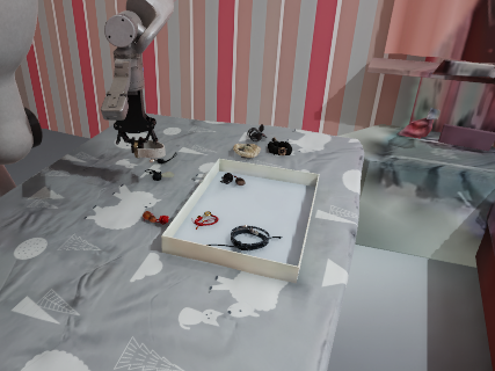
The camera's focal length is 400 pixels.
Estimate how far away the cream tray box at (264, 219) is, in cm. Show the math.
Physical size ≈ 24.6 cm
Endpoints: (186, 202), (308, 229)
Size in the image = sqrt((308 - 186)^2 + (229 - 202)^2) = 125 px
Depth = focal length * physical size / size in the image = 400 * 24.6 / 125 = 78.7 cm
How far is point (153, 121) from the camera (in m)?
0.89
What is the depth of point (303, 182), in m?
0.93
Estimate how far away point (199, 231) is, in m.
0.78
